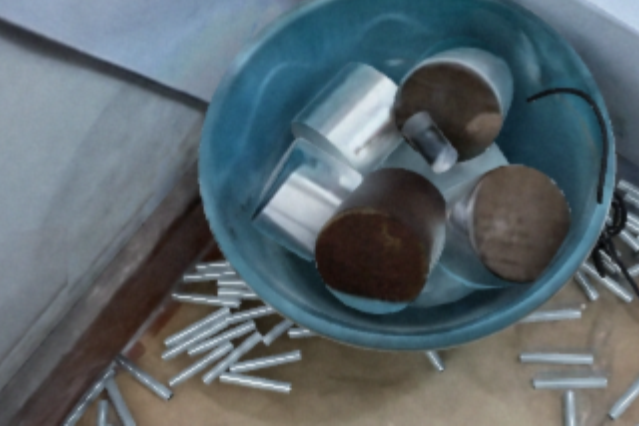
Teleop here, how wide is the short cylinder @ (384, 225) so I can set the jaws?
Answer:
Approx. 0.045 m.
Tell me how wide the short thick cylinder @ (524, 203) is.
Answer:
Approx. 0.049 m.
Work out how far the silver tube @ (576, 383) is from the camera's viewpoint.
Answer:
Approx. 0.355 m.
